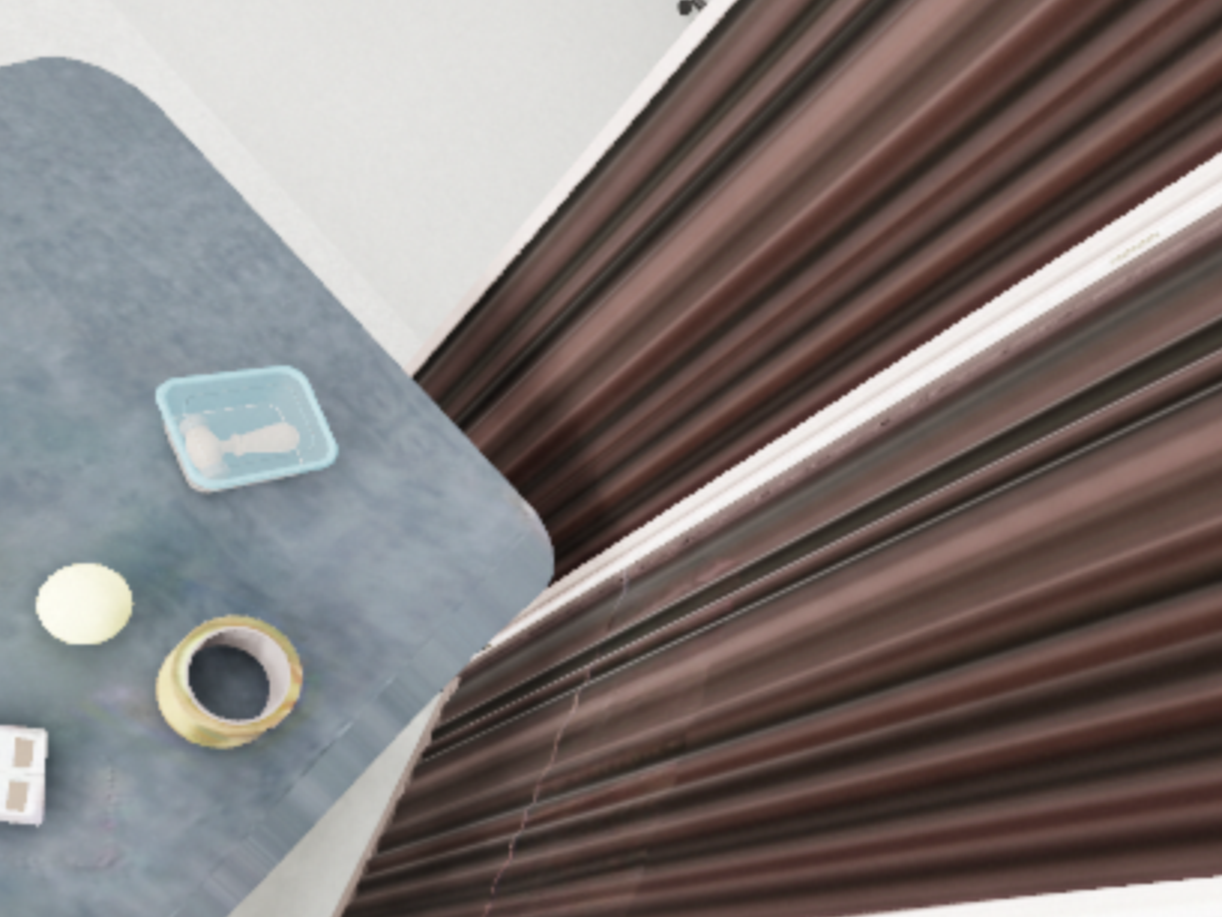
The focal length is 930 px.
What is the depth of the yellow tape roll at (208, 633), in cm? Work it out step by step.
True size ≈ 12.3 cm
Edge pixels: (230, 617), (230, 746)
Size in the image = 746 − 617 = 129 px
Distance from the camera = focal length × true size ÷ size in the image = 930 × 12.3 ÷ 129 = 88.7 cm
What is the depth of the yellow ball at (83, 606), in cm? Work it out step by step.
True size ≈ 7.2 cm
Edge pixels: (83, 563), (83, 644)
Size in the image = 644 − 563 = 81 px
Distance from the camera = focal length × true size ÷ size in the image = 930 × 7.2 ÷ 81 = 82.7 cm
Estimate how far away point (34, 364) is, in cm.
93.0
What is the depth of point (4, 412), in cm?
89.7
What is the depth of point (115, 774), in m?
0.849
